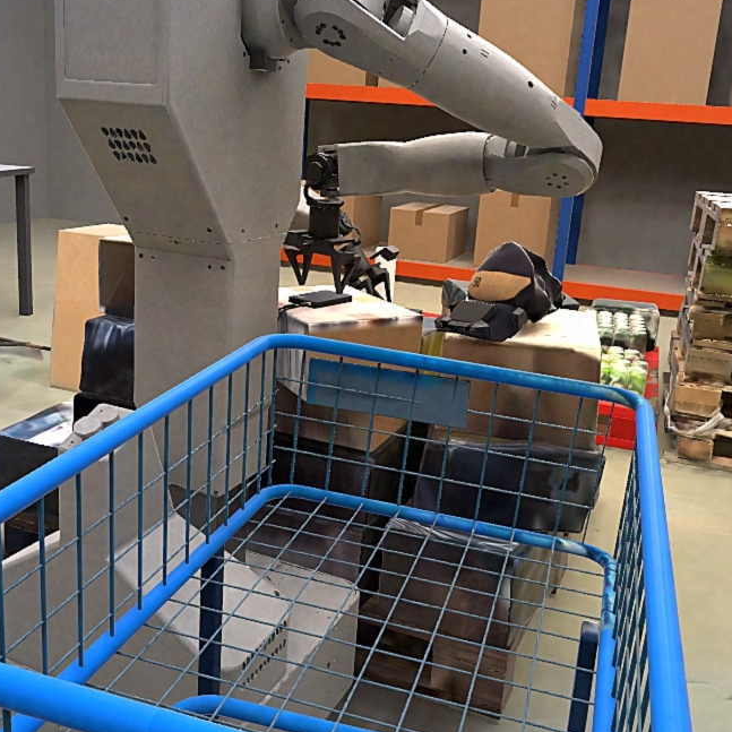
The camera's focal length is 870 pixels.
Prompt: How far back from the blue cart located at (668,673) is the power bank located at (311,301) along the optical axis in cm?
Response: 110 cm

Prompt: distance camera pixel (419,22)
Measure in cm.
Response: 120 cm

Prompt: Please tell me the depth of the dark cap located at (508,296) as seen from the camera. Measure in cm.
Response: 173 cm

